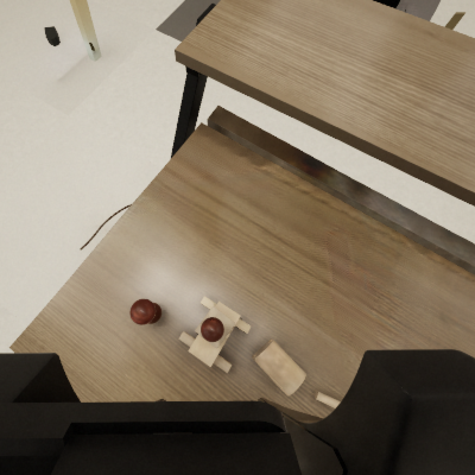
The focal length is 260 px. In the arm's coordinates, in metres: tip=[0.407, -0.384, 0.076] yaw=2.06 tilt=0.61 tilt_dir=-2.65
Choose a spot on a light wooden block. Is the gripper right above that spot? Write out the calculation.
Light wooden block: pixel (276, 360)
Spot straight below the gripper: (212, 362)
Gap right in the picture: about 0.069 m
Gap up in the picture: about 0.004 m
Picture right, in the arm's axes = (cos(yaw), sin(yaw)) = (cos(2.06), sin(2.06)) = (-0.470, 0.883)
Picture up, in the arm's axes = (-sin(yaw), cos(yaw)) = (-0.883, -0.470)
Move = gap right * picture right + gap up * picture up = 0.069 * (-0.470, 0.883) + 0.004 * (-0.883, -0.470) = (-0.036, 0.059) m
New position = tip + move = (0.407, -0.384) + (-0.036, 0.059) = (0.371, -0.325) m
Length of the move = sqrt((-0.036)^2 + 0.059^2) = 0.069 m
Lined up (within 0.02 m)? 0.069 >= 0.02, so no
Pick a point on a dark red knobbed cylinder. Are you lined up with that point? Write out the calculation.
Dark red knobbed cylinder: pixel (143, 308)
Spot straight below the gripper: (212, 362)
Gap right in the picture: about -0.072 m
Gap up in the picture: about 0.059 m
Picture right, in the arm's axes = (cos(yaw), sin(yaw)) = (cos(2.06), sin(2.06)) = (-0.470, 0.883)
Picture up, in the arm's axes = (-sin(yaw), cos(yaw)) = (-0.883, -0.470)
Move = gap right * picture right + gap up * picture up = -0.072 * (-0.470, 0.883) + 0.059 * (-0.883, -0.470) = (-0.018, -0.091) m
New position = tip + move = (0.407, -0.384) + (-0.018, -0.091) = (0.389, -0.475) m
Length of the move = sqrt((-0.018)^2 + (-0.091)^2) = 0.093 m
Lined up (within 0.02 m)? 0.093 >= 0.02, so no
